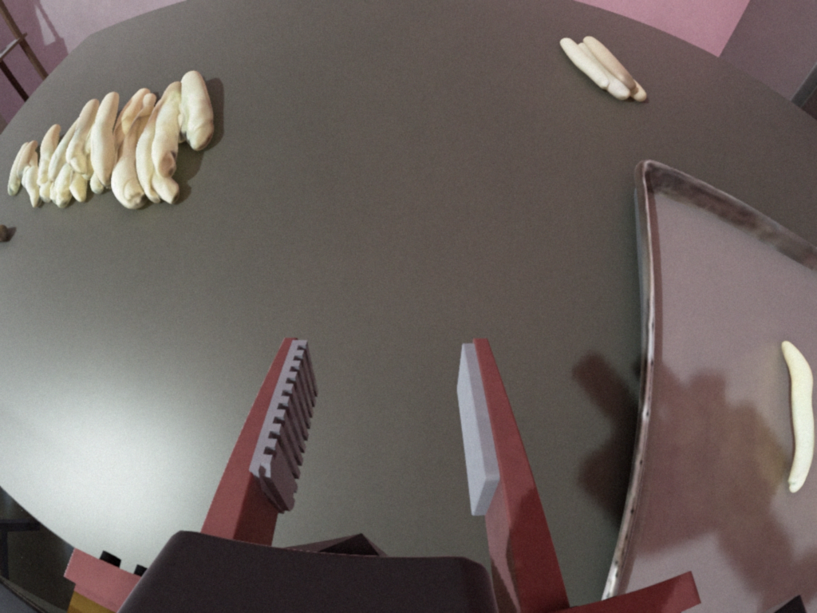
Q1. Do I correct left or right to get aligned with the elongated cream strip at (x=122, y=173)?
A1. Left

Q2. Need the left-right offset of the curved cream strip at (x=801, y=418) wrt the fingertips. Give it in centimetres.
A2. 35.8 centimetres to the right

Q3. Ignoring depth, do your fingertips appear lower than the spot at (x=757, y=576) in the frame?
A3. No

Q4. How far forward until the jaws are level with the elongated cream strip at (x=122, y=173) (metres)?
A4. 0.242 metres

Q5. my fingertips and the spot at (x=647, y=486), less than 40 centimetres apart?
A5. Yes

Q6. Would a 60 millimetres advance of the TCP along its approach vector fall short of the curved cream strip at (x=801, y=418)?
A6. No

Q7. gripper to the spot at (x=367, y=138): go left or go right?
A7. Left

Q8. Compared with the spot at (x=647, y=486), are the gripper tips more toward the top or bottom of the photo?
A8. Top

